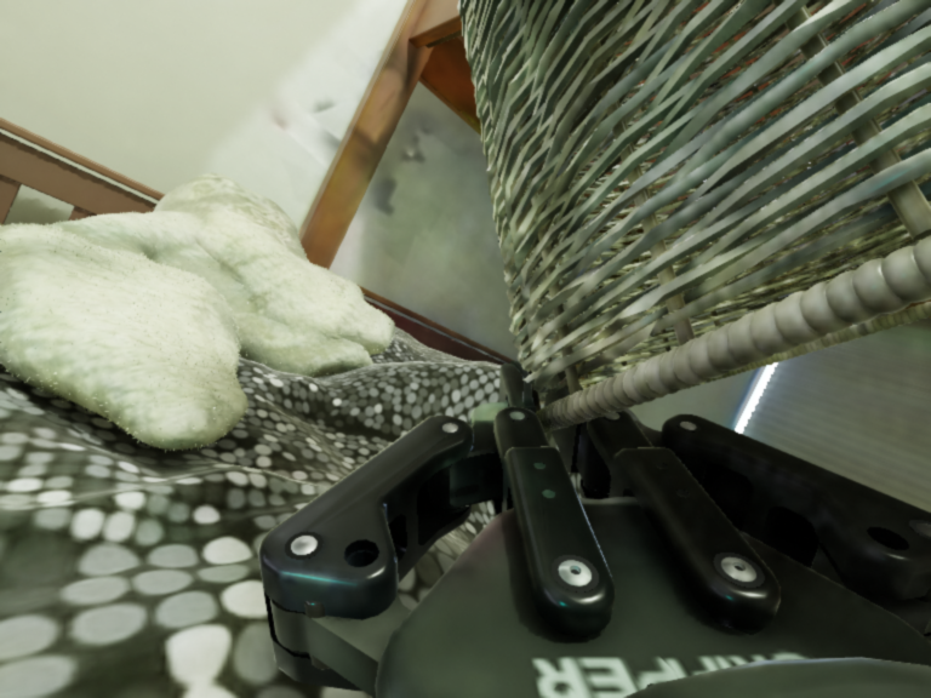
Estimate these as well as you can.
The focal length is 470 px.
Prompt: Do you need to move left to be aligned with the cream fleece blanket seen at (73, 309)? Reply YES or NO.
Response: YES.

Prompt: Tell me the along-axis distance from the gripper's tips to the cream fleece blanket seen at (73, 309). Report lengths in m. A rough figure will do. Number only.
Response: 0.16

